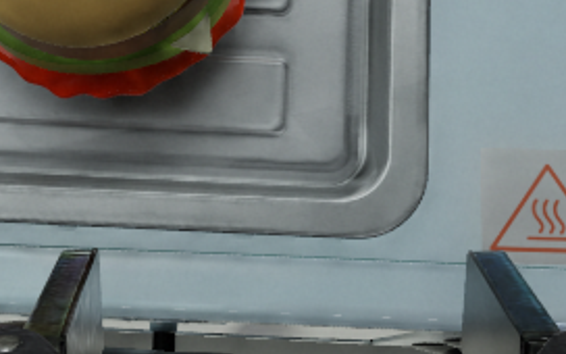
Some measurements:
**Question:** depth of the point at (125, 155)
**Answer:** ~26.0 centimetres.

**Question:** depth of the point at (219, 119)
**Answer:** ~26.3 centimetres.

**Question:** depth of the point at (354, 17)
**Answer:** ~27.1 centimetres.

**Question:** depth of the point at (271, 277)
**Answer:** ~24.8 centimetres.

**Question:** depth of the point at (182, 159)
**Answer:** ~26.1 centimetres.

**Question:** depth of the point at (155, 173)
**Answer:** ~26.0 centimetres.

